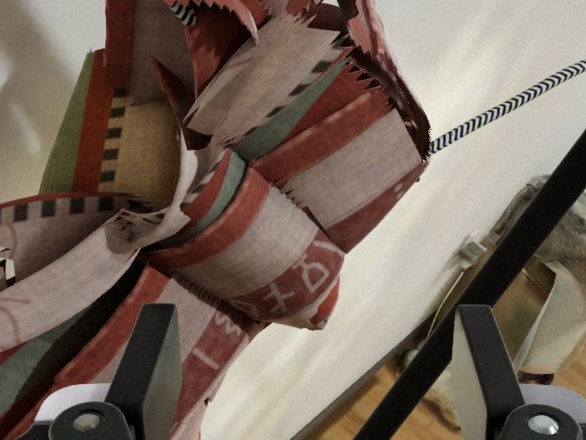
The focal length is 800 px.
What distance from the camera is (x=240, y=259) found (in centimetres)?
27.7

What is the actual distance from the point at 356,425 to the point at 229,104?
6.117 feet

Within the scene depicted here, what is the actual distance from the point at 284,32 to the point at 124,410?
0.504 feet

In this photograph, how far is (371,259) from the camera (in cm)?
127.9

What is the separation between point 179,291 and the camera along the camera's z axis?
28.8cm

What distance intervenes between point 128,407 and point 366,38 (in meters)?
0.182

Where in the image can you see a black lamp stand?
(435, 360)

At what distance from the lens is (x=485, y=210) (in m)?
2.063

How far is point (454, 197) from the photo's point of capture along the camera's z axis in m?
1.558

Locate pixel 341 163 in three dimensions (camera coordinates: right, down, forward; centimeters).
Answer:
(1.7, -2.0, 27.7)

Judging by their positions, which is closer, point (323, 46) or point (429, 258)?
point (323, 46)

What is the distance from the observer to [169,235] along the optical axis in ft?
0.866

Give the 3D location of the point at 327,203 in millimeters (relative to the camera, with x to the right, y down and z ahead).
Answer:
(12, -6, 285)

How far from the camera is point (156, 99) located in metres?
0.322

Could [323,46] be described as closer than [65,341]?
Yes

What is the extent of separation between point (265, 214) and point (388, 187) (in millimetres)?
50

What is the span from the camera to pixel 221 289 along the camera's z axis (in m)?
0.293

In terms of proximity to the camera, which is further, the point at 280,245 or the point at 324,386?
the point at 324,386
